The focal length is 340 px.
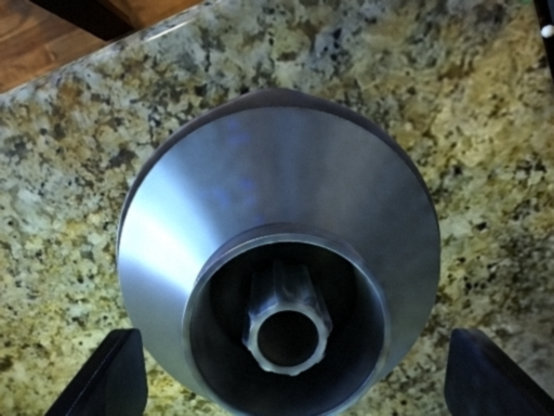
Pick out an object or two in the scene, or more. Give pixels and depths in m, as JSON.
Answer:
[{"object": "grey lid", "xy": [301, 220], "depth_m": 0.096}]

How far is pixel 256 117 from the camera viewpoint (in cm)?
12.0

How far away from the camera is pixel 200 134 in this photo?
12.1cm

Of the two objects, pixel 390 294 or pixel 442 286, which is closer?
pixel 390 294

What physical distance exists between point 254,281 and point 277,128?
5.1cm

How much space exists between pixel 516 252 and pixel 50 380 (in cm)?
38.6

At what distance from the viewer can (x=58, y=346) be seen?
277 millimetres

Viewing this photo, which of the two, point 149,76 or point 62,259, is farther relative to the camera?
point 62,259

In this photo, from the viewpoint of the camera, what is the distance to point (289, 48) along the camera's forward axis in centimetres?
23.3

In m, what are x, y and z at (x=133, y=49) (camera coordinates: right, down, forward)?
(-0.097, -0.107, 0.233)

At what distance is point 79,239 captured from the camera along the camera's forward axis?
259 millimetres

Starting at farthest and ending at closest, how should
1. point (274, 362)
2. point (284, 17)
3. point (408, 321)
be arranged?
point (284, 17), point (408, 321), point (274, 362)

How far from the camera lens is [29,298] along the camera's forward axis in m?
0.269

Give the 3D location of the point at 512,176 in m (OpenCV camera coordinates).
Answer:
(0.172, -0.023, 0.252)

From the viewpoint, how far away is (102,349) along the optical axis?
2.90 inches

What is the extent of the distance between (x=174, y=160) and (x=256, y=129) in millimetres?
31

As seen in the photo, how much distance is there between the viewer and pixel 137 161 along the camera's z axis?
24.8 cm

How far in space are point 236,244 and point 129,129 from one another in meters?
0.194
